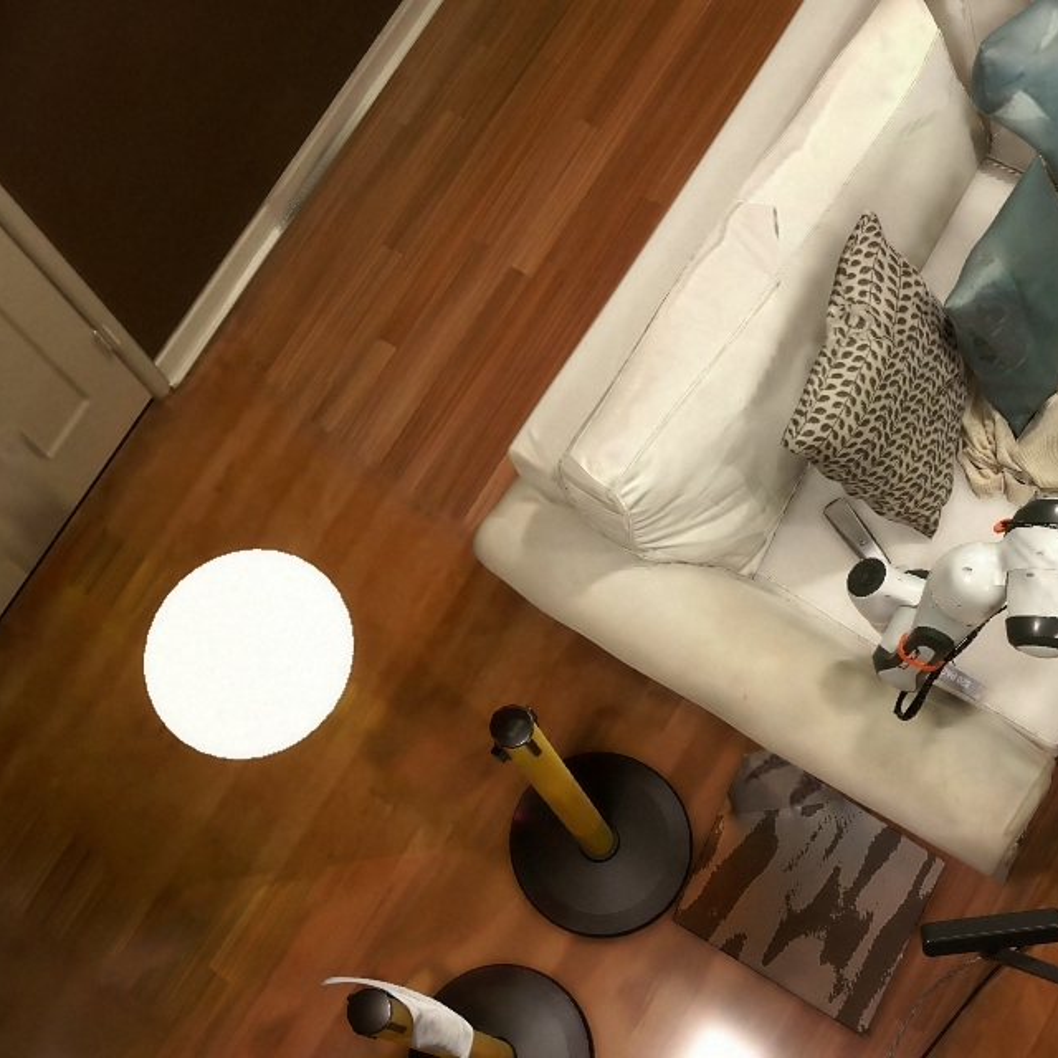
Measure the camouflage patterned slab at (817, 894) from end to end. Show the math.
True size: about 42.7 cm
Opposite edges: (711, 829), (905, 948)
Size in pixels = sqrt((905 - 711)^2 + (948 - 829)^2) = 228 px
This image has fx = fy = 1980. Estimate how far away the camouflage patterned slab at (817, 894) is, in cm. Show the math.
Depth = focal length * true size / size in pixels = 1980 * 42.7 / 228 = 370.8 cm
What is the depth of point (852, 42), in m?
3.393
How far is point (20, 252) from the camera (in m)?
3.655
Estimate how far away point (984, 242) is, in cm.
331.1
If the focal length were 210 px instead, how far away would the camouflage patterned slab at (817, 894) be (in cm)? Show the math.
Depth = focal length * true size / size in pixels = 210 * 42.7 / 228 = 39.3 cm
